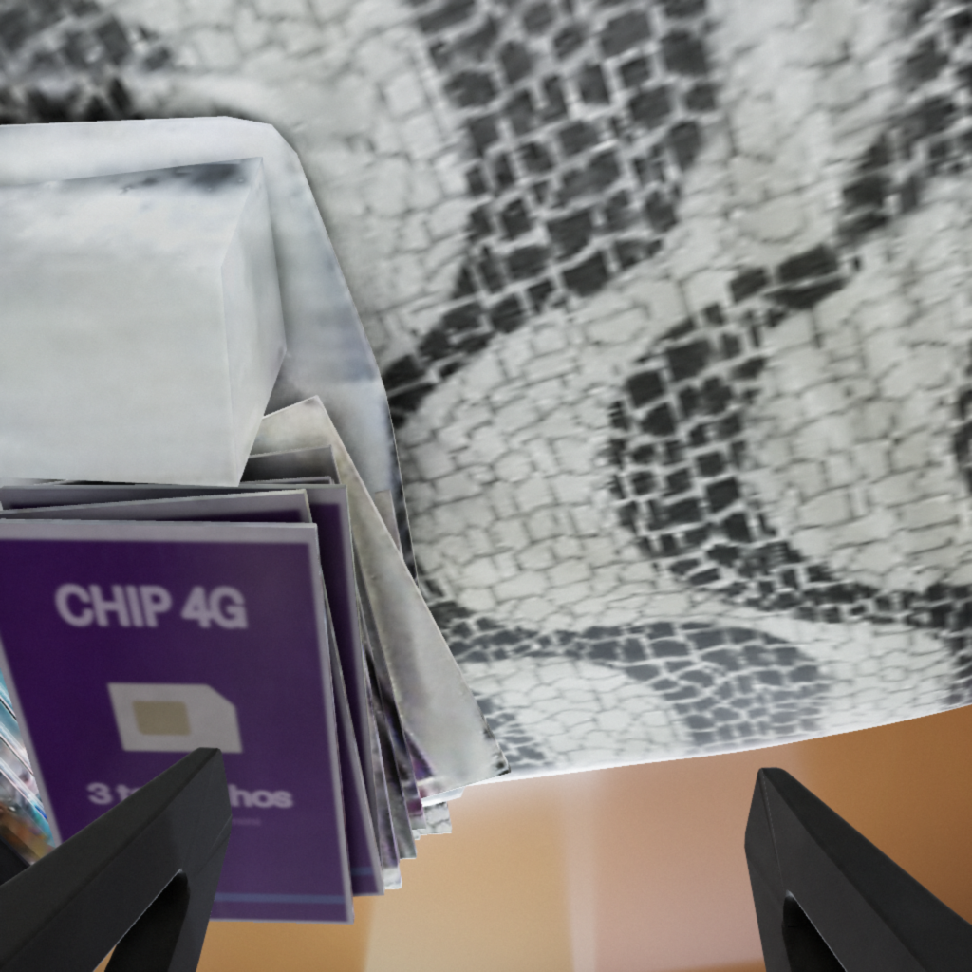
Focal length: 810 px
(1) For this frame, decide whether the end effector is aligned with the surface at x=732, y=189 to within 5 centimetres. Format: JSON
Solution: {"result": false}
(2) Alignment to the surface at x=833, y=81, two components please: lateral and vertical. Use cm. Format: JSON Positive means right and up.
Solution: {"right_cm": 4.9, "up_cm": 8.6}
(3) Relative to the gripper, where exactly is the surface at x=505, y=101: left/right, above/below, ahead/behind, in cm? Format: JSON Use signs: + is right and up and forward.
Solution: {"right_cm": 0.1, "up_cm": 8.3, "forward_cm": 5.9}
